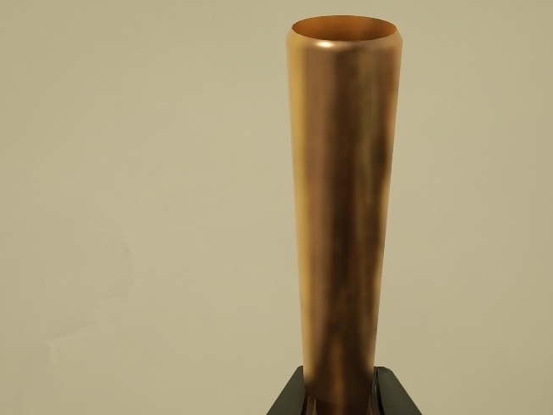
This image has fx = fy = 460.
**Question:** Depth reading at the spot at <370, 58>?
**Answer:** 44 mm

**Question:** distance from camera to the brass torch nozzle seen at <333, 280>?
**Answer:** 60 mm

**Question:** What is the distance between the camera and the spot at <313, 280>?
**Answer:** 62 mm

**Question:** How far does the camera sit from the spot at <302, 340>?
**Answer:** 74 mm

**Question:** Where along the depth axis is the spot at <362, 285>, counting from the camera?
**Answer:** 61 mm

